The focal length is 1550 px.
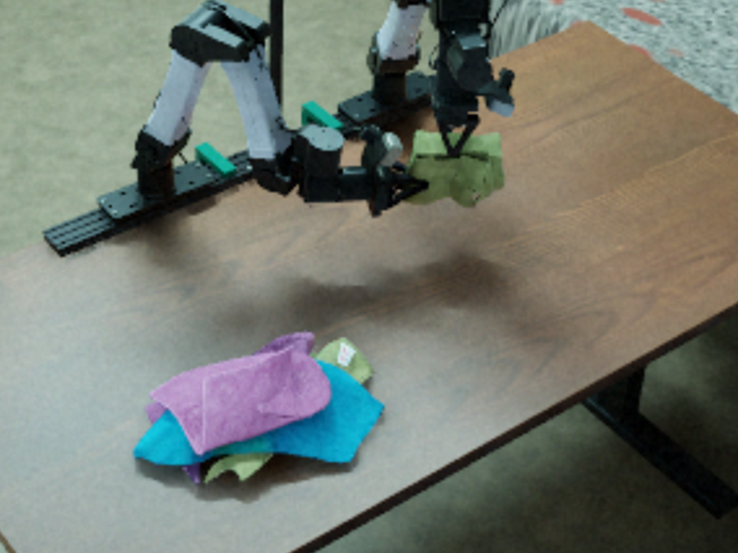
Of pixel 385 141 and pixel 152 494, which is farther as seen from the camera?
pixel 385 141

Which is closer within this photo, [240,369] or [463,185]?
[240,369]

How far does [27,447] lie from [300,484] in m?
0.403

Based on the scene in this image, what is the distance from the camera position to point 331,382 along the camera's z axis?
2.314 m

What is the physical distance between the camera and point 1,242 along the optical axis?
12.423 ft

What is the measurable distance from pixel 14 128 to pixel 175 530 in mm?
2236

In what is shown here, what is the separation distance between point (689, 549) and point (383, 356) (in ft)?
3.290

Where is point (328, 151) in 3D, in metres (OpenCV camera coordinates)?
(-0.062, -0.193, 2.411)

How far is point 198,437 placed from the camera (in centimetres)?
221.4

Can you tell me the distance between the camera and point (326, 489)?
2215 millimetres

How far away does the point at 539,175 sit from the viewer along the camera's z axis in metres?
2.798

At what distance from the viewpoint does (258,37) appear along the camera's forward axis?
7.891ft

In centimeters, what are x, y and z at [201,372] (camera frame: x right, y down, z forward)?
(-25.2, 14.5, 234.0)

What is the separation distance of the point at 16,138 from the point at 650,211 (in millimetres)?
2006

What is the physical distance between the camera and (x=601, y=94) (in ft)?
9.847

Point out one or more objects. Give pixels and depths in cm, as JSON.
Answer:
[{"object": "blue cloth", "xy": [354, 401], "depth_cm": 231.7}, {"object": "purple cloth", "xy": [201, 401], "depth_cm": 226.0}, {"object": "folded green cloth", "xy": [469, 167], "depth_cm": 251.1}]

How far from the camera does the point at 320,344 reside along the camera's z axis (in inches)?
96.34
